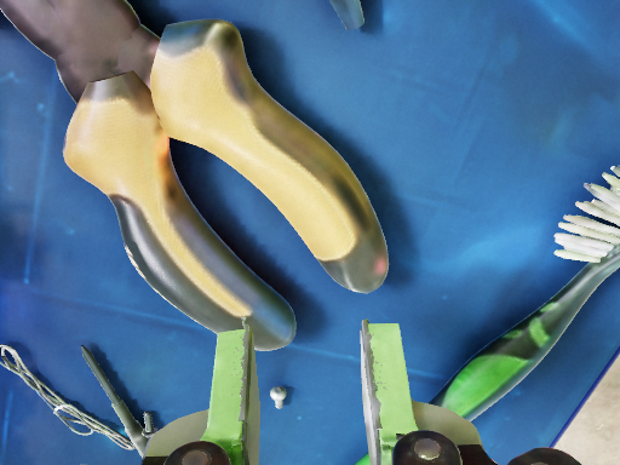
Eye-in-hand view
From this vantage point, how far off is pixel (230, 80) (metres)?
0.17m
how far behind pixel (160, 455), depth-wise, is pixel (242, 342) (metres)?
0.03m
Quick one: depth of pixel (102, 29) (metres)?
0.16m
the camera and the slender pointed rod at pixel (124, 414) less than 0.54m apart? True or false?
true
